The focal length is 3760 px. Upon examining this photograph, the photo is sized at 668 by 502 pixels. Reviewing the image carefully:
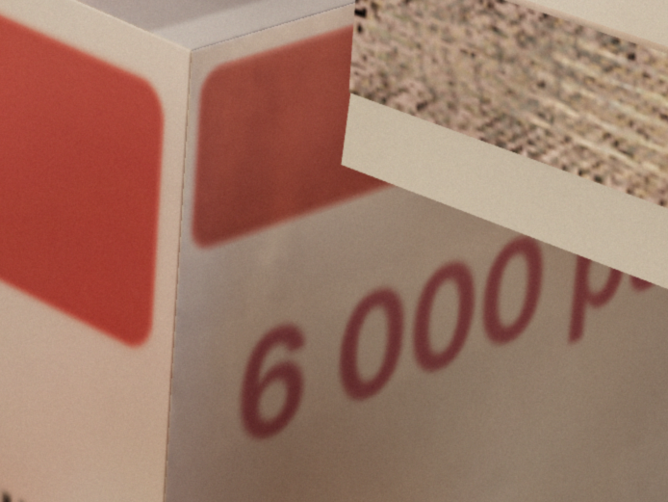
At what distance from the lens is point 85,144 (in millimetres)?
791

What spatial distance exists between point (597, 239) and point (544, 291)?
0.544ft

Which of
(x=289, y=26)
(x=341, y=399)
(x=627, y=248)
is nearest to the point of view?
(x=627, y=248)

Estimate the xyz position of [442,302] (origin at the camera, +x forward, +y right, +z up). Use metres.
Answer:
(0.847, 0.024, -0.012)

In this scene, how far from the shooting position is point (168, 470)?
0.796 metres

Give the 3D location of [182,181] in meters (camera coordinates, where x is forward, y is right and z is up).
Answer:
(0.773, -0.031, 0.014)

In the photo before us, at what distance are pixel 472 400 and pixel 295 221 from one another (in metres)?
0.086

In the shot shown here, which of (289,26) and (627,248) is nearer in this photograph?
(627,248)

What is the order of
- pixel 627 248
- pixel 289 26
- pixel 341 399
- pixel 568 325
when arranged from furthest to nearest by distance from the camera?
pixel 568 325, pixel 341 399, pixel 289 26, pixel 627 248

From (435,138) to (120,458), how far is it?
0.118 m

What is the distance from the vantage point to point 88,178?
31.20 inches

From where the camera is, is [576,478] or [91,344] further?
[576,478]

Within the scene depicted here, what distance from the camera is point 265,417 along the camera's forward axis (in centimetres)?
81.4

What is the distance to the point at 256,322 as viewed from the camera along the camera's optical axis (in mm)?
802

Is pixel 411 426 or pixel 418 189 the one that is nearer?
pixel 418 189

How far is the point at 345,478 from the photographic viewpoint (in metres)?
0.841

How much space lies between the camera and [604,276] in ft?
2.917

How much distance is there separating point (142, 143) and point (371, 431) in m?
0.102

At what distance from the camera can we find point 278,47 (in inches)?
30.74

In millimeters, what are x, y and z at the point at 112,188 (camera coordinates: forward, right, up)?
(788, -47, 13)

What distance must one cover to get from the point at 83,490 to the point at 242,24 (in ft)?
0.368

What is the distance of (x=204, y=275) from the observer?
0.786 metres
